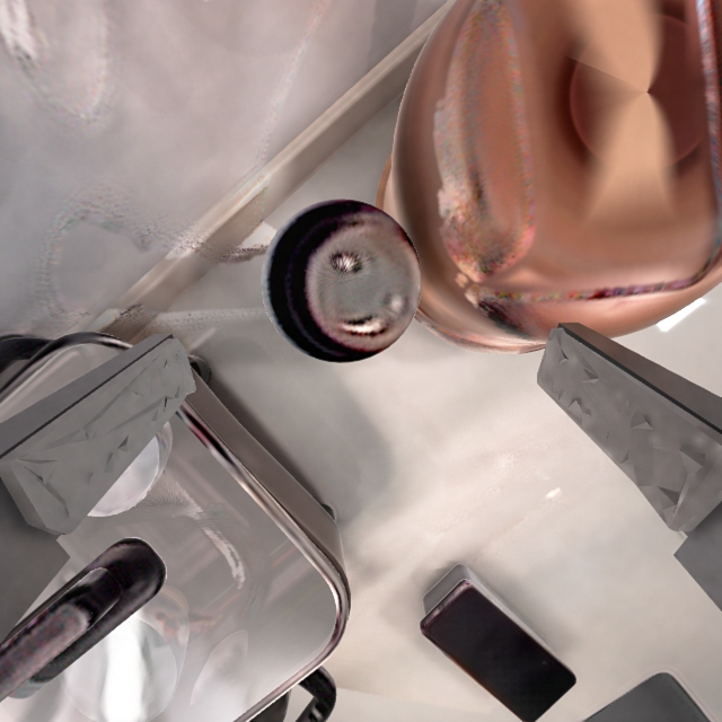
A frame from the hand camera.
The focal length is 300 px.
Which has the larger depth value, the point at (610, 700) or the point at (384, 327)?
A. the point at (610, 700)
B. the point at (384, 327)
A
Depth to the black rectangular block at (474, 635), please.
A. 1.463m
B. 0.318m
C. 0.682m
B
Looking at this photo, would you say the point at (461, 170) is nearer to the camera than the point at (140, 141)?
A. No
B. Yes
B
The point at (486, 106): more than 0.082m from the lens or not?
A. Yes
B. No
A
